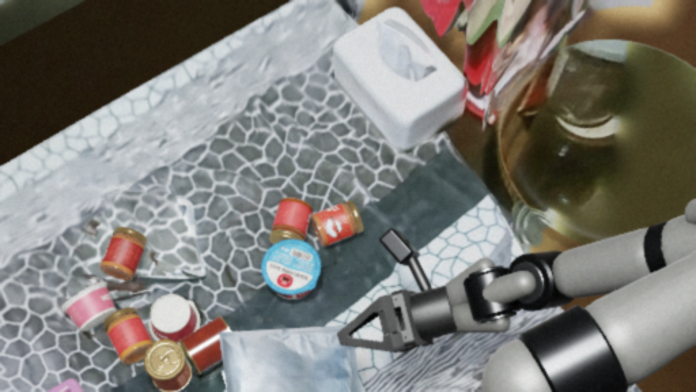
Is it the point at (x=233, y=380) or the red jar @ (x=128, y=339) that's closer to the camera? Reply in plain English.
Comparing how far the point at (x=233, y=380) and the red jar @ (x=128, y=339) are from the camera, the nearer is the point at (x=233, y=380).

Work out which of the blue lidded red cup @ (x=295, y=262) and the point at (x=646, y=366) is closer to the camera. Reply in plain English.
From the camera's viewpoint, the closer of the blue lidded red cup @ (x=295, y=262) and the point at (x=646, y=366) is the point at (x=646, y=366).

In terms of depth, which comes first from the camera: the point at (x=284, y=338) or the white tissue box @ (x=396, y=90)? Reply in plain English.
Of the white tissue box @ (x=396, y=90) and the point at (x=284, y=338), the one nearer the lens is the point at (x=284, y=338).

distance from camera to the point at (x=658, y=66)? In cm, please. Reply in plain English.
In camera coordinates, the point at (x=658, y=66) has a depth of 160 cm.

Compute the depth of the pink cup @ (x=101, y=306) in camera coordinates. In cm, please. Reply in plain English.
From the lens, the pink cup @ (x=101, y=306) is about 144 cm away.

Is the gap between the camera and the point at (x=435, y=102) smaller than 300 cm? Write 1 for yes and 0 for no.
1

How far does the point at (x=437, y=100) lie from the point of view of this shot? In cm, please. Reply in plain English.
The distance from the camera to the point at (x=437, y=100) comes out to 152 cm.

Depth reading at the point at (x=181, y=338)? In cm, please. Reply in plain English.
In camera coordinates, the point at (x=181, y=338) has a depth of 146 cm.

